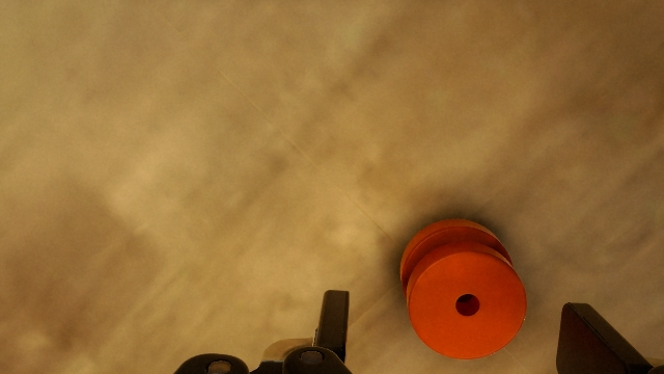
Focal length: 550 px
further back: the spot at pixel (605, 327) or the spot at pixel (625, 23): spot at pixel (625, 23)
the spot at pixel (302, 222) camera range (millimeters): 190
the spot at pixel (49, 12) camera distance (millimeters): 179
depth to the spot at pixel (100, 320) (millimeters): 203
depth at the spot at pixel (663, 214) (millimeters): 182
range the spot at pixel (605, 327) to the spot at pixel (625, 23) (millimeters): 93
